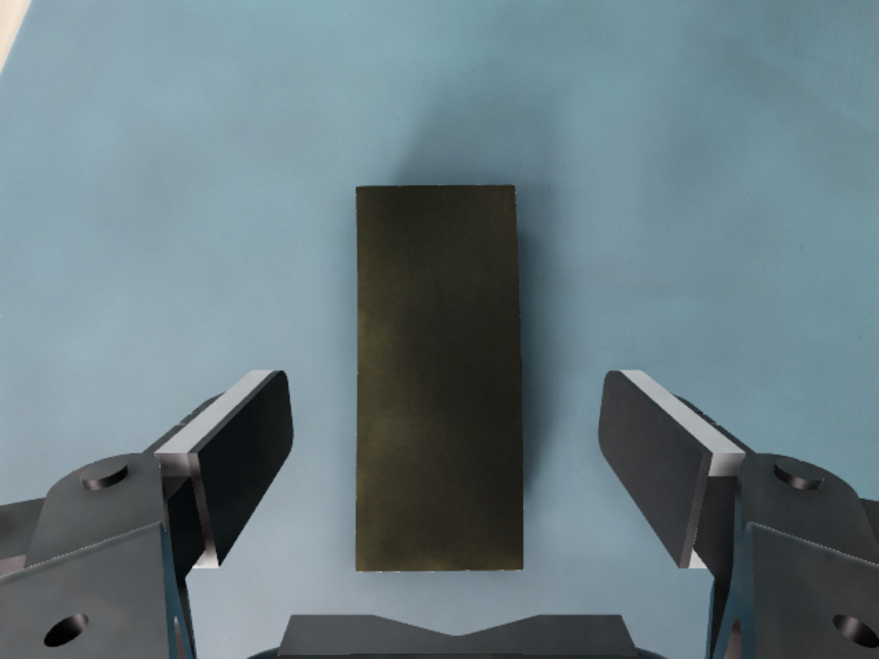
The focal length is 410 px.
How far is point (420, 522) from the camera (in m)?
0.115
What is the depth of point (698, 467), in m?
0.064
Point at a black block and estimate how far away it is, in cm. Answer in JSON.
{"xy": [460, 481], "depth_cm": 11.6}
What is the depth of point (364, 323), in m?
0.119
